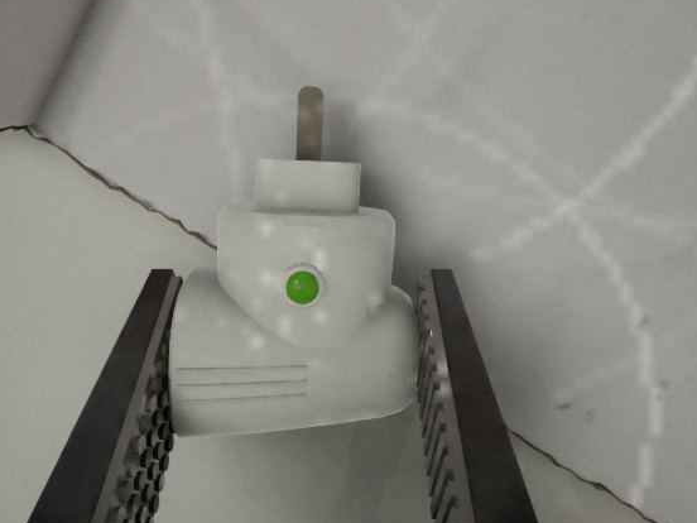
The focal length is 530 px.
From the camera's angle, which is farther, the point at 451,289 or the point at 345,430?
the point at 345,430

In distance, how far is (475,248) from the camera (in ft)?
0.548

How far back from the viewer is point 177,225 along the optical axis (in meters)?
0.173

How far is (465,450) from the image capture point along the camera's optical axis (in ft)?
0.293

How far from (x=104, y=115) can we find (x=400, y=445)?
15.0 centimetres

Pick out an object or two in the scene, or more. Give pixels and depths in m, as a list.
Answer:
- white repellent heater [298, 356]: 0.108 m

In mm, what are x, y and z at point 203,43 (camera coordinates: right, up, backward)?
(-43, 65, -154)

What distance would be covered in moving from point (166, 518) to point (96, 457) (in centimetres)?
14.4

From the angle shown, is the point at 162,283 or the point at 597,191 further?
the point at 597,191

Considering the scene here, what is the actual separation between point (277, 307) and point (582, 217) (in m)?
0.104

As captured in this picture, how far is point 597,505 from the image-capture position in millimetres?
195

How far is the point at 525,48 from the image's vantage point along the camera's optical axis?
0.149 m

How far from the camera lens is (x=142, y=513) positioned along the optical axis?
9.4cm

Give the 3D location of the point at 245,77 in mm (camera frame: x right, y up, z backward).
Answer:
(-31, 55, -156)

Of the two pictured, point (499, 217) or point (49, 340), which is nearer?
point (499, 217)

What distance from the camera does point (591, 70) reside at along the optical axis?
149 millimetres

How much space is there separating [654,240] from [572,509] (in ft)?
0.338

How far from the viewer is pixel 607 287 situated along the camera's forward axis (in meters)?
0.168
